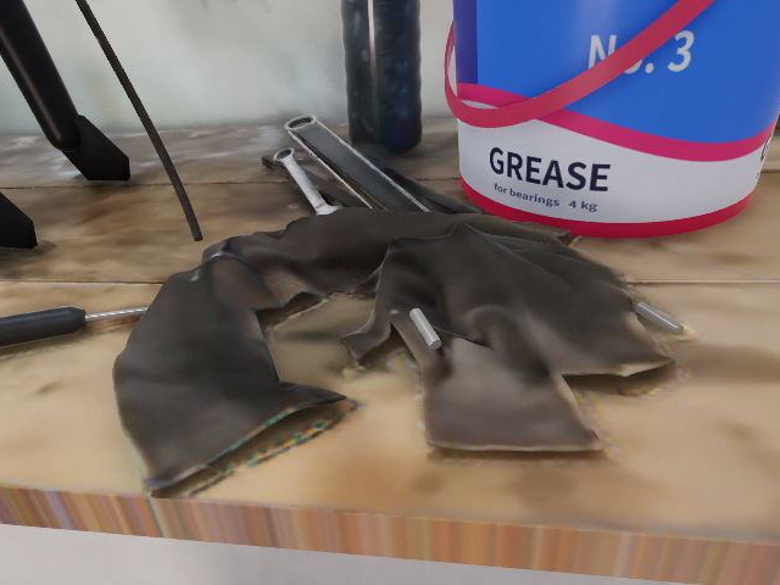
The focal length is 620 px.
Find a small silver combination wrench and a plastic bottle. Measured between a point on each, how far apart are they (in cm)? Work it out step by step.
Small silver combination wrench: at (296, 171), depth ≈ 43.5 cm
Plastic bottle: at (380, 62), depth ≈ 44.2 cm
Offset across the image ≈ 9.9 cm
Depth offset = 44.2 − 43.5 = 0.7 cm
Distance = √(offset across the image² + depth offset²) = √(9.9² + 0.7²) = 9.9 cm
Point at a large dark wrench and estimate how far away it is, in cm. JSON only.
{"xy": [394, 200], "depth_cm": 38.6}
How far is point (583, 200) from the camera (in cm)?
33.2
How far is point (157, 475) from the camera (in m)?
0.214
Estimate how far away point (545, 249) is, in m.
0.314
